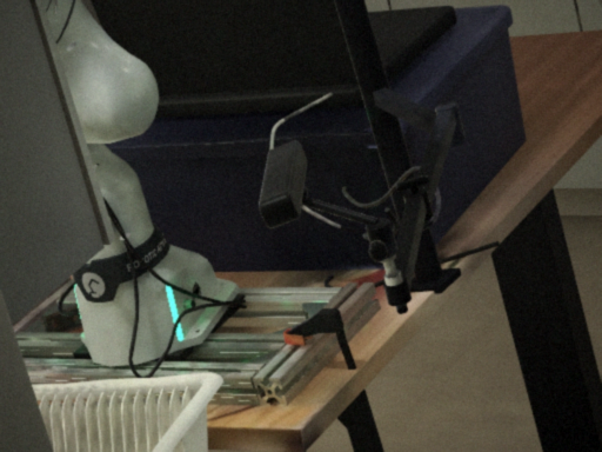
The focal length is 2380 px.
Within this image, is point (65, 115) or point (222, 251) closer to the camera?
point (65, 115)

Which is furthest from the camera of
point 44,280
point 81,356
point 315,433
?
point 81,356

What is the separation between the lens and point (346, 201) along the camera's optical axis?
3098mm

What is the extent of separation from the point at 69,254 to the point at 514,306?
194.6 centimetres

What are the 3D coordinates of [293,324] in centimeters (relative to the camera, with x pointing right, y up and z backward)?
(-1.0, -12.5, -302.9)

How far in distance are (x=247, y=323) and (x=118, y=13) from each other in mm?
480

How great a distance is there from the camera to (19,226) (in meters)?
1.984

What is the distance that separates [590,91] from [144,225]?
884mm

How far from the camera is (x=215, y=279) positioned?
3061mm

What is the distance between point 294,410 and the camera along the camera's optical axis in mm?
2813

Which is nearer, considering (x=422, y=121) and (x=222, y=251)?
(x=422, y=121)

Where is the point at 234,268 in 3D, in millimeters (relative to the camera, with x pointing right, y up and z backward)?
(-90, -58, -3248)

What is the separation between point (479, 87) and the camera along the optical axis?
10.712 ft

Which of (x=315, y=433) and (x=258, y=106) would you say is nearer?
(x=315, y=433)

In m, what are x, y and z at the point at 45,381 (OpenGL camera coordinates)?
(-0.324, -0.197, -3.018)

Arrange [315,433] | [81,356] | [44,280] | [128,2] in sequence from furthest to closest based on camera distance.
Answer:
[128,2] > [81,356] > [315,433] > [44,280]

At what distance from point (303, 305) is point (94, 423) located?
432 millimetres

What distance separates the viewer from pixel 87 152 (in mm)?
2053

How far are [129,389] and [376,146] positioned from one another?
521mm

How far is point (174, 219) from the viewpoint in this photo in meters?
3.260

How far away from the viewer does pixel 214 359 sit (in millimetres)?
2969

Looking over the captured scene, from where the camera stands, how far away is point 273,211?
227.8cm

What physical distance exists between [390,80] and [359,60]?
0.872ft
